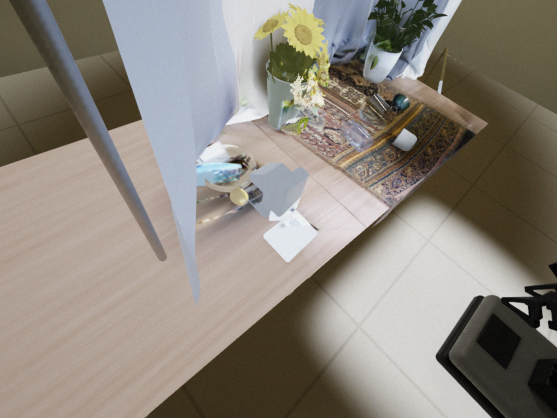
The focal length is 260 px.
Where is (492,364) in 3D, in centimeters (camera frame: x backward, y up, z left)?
(-118.5, -69.9, -95.9)

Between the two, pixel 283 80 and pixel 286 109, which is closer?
pixel 283 80

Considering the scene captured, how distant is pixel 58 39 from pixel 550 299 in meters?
0.904

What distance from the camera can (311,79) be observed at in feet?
2.622

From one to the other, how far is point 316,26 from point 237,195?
0.525 metres

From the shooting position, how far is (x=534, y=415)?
43.22 inches

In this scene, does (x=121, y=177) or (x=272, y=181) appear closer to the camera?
(x=121, y=177)

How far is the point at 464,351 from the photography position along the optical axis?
3.937 ft

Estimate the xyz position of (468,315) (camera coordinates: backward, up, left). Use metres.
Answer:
(-1.395, -0.563, -1.005)

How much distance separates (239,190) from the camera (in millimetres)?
783

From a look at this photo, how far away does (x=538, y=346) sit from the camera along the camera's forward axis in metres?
1.263

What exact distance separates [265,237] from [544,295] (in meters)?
0.653

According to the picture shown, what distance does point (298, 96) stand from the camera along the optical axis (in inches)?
31.65

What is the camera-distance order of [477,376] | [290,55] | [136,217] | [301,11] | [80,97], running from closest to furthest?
[80,97] → [136,217] → [301,11] → [290,55] → [477,376]

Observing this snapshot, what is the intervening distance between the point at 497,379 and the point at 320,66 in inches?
58.82

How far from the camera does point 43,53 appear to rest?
0.213 metres

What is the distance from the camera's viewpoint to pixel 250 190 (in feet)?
2.688
